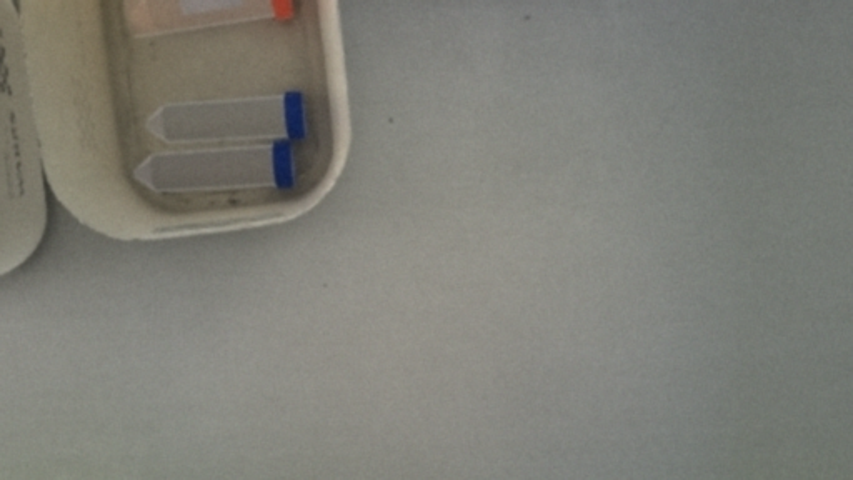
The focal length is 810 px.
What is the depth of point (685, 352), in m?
0.66
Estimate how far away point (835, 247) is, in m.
0.67
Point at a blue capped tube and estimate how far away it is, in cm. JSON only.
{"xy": [259, 172], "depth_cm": 58.2}
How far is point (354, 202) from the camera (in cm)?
62.3
